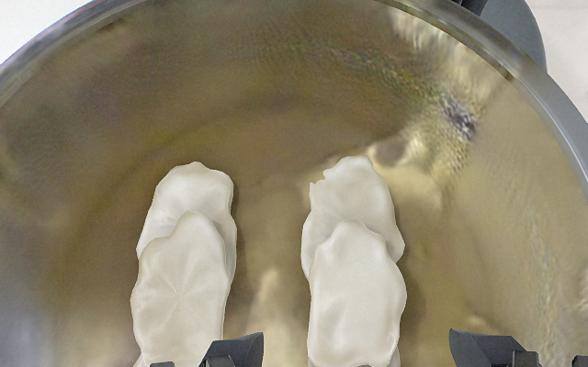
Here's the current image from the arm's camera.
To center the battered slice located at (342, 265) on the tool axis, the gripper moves 0.2 cm to the left and 1.1 cm up.
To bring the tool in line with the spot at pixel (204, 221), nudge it left.
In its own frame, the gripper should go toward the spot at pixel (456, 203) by 5.8 cm to the right and 4.0 cm up.
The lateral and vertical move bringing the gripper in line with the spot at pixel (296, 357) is 2.4 cm to the left and 3.3 cm down.
